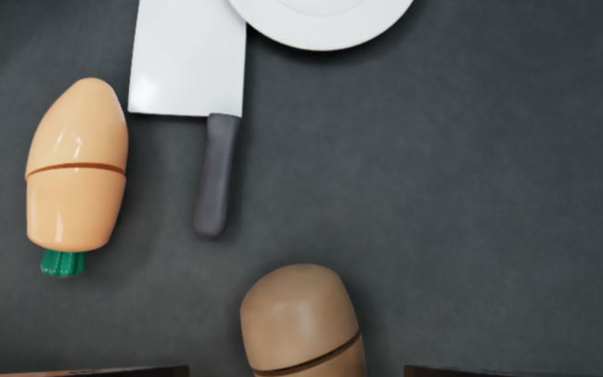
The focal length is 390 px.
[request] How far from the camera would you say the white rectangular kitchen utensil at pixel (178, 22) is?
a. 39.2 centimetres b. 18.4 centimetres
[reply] b
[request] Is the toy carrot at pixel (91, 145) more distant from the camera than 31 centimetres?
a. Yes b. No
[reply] b
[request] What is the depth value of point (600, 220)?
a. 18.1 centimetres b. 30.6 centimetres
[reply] a
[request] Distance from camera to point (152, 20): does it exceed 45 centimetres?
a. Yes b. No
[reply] b
